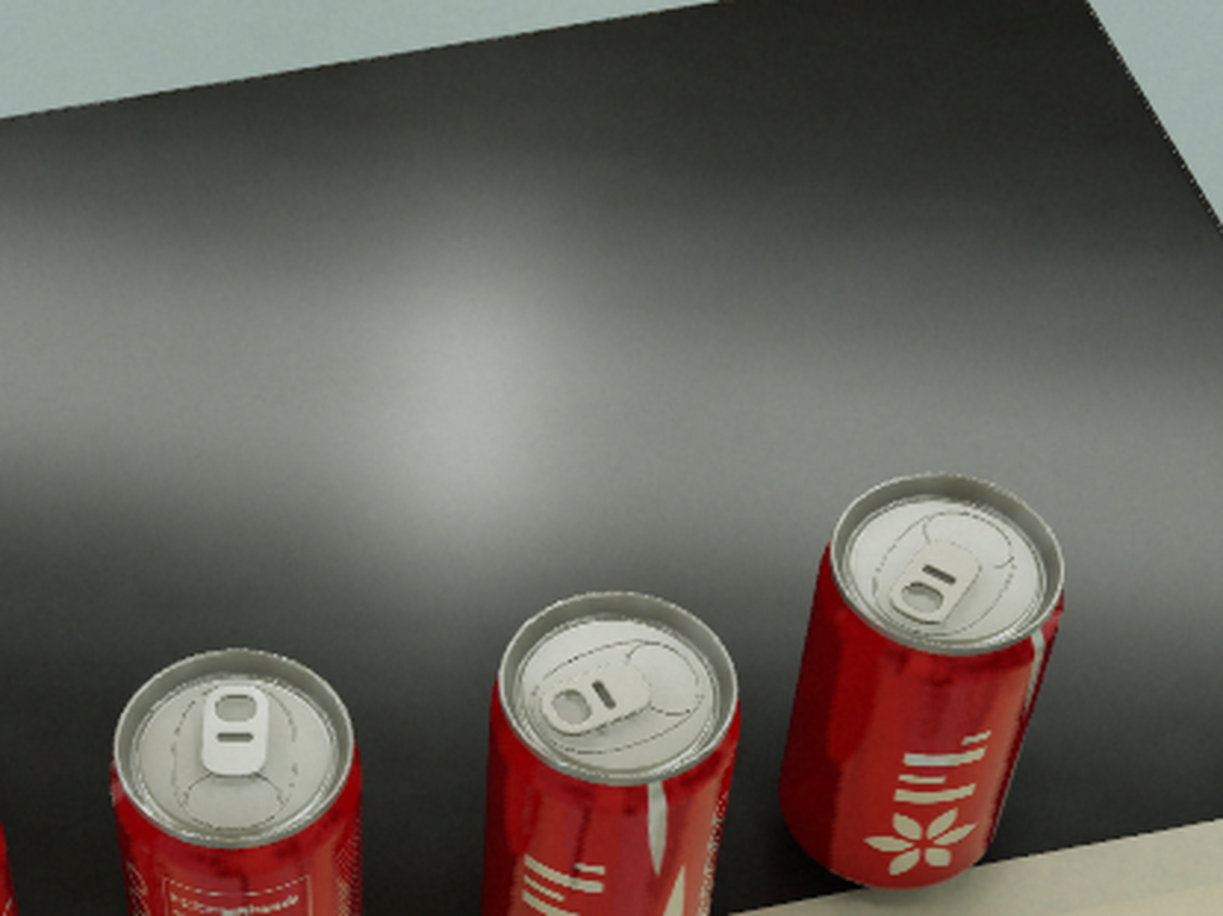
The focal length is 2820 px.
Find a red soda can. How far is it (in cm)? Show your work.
Position in the image: (885, 805)
Edge pixels: (866, 886), (968, 477)
Size in pixels = √((968 − 866)² + (886 − 477)²) = 422 px
Actual size ≈ 10.7 cm
Distance from the camera = focal length × actual size / size in pixels = 2820 × 10.7 / 422 = 71.5 cm
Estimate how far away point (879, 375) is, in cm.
81.9
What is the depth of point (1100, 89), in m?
0.890
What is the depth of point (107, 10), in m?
2.184
